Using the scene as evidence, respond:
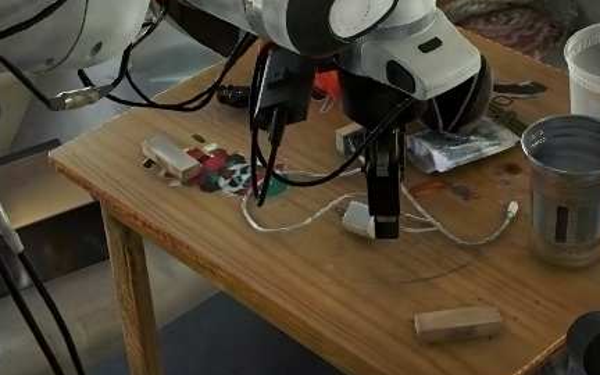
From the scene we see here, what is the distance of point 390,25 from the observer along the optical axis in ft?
3.802

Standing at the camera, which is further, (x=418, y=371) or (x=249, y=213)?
(x=249, y=213)

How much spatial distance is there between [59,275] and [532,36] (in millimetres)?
967

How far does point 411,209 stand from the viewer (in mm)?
1490

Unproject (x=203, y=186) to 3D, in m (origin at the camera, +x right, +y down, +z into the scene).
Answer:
(-0.103, -0.001, 1.544)

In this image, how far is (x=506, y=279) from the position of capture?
1.390 m

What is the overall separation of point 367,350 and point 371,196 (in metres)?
0.164

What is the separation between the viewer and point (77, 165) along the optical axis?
1.591m

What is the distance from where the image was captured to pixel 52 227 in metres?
2.301

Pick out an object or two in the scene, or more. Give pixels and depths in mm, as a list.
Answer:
- white charger cable (510,213): 1462 mm
- wooden block (170,157): 1566 mm
- cup (567,217): 1354 mm

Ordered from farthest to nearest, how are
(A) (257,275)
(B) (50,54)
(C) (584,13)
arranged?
(C) (584,13) > (A) (257,275) > (B) (50,54)

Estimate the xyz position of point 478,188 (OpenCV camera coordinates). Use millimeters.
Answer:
(185, 1, 1512)

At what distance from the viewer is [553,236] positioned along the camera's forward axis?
1374 millimetres

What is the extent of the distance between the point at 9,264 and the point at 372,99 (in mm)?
1224

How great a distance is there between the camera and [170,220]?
1.500 metres

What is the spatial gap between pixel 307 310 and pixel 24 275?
105.2 cm

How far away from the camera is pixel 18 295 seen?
814 mm

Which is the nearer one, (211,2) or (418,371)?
(211,2)
